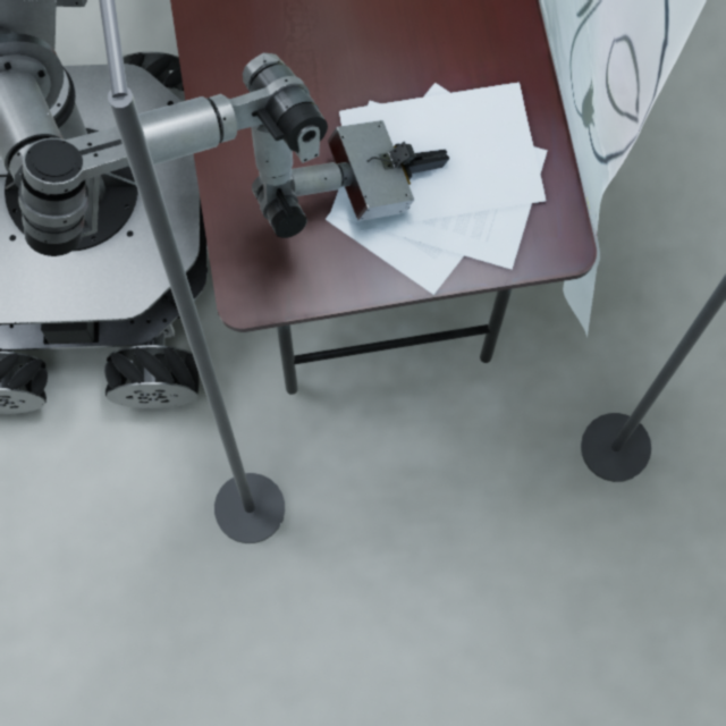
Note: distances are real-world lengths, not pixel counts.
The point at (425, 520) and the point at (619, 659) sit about 1.5 feet from each other.
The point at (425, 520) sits 9.9 feet from the camera.
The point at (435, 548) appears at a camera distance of 9.8 feet.
